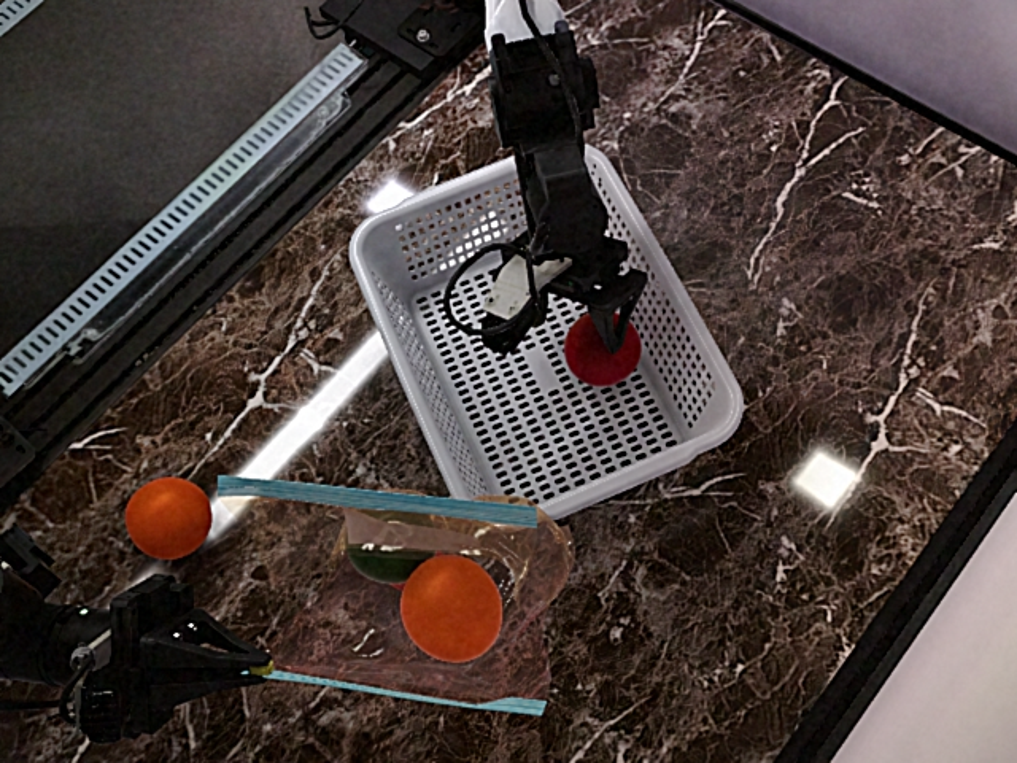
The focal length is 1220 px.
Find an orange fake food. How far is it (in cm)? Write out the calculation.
Pixel: (469, 611)
Edge pixels: (400, 611), (501, 611)
Size in the image = 501 - 400 = 101 px
Physical size ≈ 7.4 cm
Depth = focal length * physical size / size in the image = 1220 * 7.4 / 101 = 89.4 cm
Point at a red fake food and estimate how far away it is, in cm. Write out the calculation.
Pixel: (590, 345)
Edge pixels: (564, 344), (640, 359)
Size in the image = sqrt((640 - 564)^2 + (359 - 344)^2) = 77 px
Physical size ≈ 7.3 cm
Depth = focal length * physical size / size in the image = 1220 * 7.3 / 77 = 115.7 cm
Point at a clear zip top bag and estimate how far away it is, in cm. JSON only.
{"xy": [291, 520], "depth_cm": 85.2}
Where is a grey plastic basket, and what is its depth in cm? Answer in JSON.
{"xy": [377, 231], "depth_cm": 117.1}
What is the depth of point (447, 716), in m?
1.062
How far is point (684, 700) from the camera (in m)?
1.054
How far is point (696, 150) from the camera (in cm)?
130.9
